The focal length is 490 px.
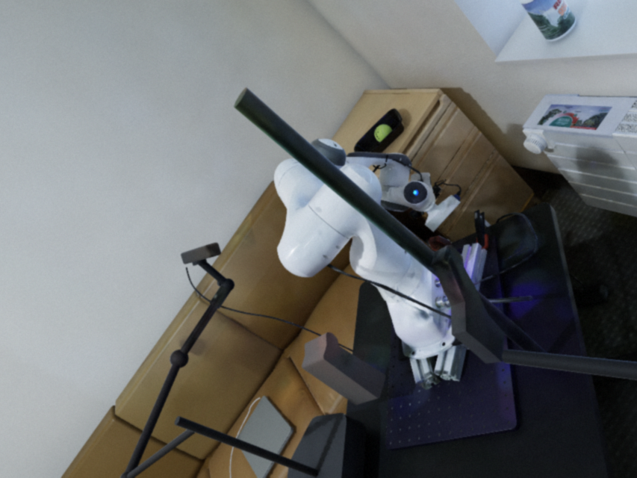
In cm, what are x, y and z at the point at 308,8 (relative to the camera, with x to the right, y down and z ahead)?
(-4.2, -94.7, 200.9)

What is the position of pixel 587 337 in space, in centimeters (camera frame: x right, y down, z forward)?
(90.9, 33.2, 162.1)

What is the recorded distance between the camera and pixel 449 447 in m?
0.95

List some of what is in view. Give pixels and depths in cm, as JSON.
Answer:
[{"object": "cabinet drawer", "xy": [440, 140], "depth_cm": 175.8}]

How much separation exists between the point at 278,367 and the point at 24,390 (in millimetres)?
1005

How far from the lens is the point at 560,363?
2.017 ft

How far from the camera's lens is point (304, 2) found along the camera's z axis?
2.00 m

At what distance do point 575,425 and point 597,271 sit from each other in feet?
3.60

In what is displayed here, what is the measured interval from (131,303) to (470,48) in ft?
5.29

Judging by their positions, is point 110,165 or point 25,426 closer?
point 110,165

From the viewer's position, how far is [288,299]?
2.10 m

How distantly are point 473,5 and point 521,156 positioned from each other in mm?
795

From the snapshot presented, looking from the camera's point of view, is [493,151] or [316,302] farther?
[316,302]

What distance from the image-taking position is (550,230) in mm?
1045

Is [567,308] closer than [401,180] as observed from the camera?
Yes

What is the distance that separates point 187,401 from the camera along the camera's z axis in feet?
6.79

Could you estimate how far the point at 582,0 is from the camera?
1.32 metres

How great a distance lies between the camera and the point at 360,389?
1021mm
